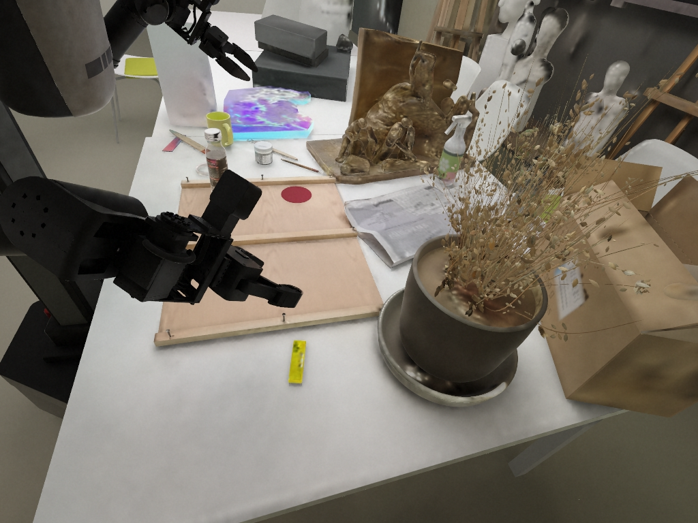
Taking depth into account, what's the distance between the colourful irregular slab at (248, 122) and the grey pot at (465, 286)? ~111.1 cm
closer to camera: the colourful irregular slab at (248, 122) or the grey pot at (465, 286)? The grey pot
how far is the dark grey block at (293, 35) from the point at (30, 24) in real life ~138.0 cm
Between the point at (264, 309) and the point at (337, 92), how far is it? ~130.5 cm
